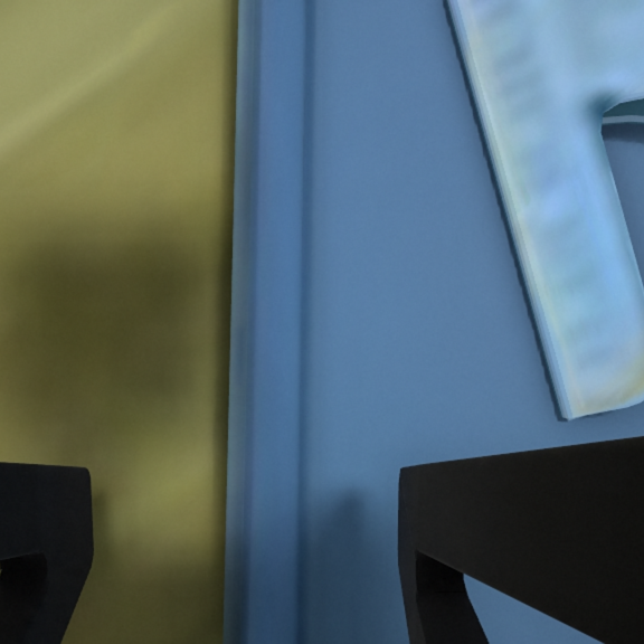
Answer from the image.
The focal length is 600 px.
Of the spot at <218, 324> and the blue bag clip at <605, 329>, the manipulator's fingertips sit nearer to the spot at <218, 324>.
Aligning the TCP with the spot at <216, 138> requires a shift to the left.
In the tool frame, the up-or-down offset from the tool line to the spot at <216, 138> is 6.1 cm up.
